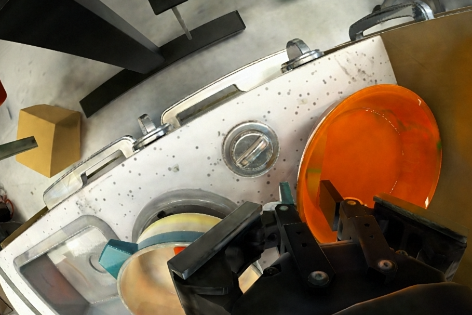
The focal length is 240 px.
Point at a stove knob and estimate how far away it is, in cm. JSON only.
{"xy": [255, 146], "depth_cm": 19.4}
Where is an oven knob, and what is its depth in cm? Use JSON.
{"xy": [293, 54], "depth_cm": 24.9}
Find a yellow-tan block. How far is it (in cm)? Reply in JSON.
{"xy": [58, 149], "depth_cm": 55.6}
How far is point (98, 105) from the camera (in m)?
0.636
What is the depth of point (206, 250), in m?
0.085
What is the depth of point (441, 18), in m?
0.121
